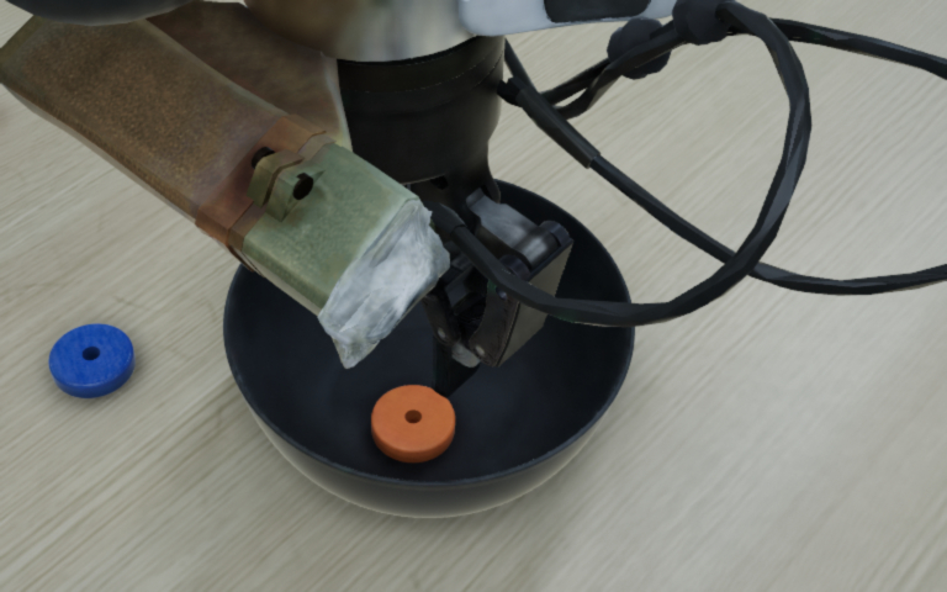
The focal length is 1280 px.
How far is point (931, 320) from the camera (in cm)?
63.2
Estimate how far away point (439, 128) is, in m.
0.387
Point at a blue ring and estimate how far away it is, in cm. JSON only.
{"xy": [74, 359], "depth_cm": 58.4}
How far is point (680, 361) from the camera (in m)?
0.609
